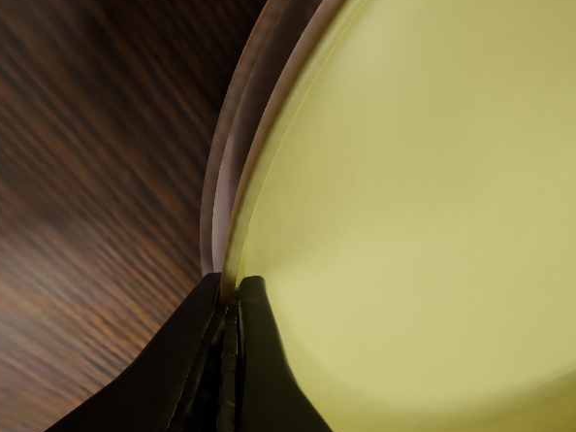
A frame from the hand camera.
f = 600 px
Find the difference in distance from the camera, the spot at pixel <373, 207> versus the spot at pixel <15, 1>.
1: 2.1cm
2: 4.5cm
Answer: 1
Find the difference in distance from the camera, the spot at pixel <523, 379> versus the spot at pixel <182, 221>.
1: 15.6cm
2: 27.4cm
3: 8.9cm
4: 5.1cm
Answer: 4
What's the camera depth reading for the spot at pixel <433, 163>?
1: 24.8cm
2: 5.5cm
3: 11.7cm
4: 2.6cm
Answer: 3
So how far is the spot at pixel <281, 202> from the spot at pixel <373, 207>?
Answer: 2.0cm
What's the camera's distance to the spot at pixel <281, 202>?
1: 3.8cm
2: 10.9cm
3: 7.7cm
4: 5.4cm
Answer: 2
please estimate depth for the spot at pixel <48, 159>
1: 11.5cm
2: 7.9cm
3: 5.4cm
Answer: 1
